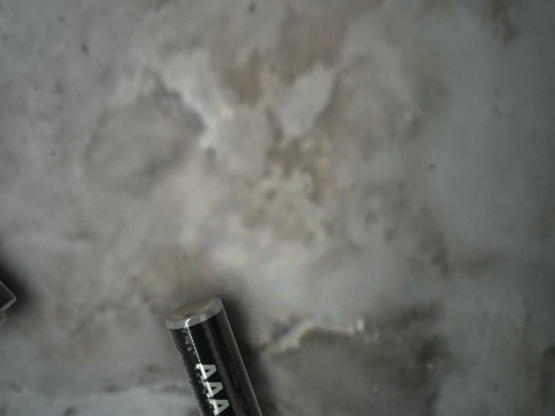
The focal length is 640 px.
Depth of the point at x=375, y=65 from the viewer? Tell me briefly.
Close to 11.1 cm.

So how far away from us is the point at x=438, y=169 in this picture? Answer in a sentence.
Its depth is about 11.4 cm.

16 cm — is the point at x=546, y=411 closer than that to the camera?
Yep

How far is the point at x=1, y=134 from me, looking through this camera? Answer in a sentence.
It's about 11.3 cm away.

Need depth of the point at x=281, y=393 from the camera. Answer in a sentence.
The camera is 12.2 cm from the point at x=281, y=393.

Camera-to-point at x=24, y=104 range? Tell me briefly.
11.2 cm, roughly.

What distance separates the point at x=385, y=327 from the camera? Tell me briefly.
Roughly 11.9 cm from the viewpoint.

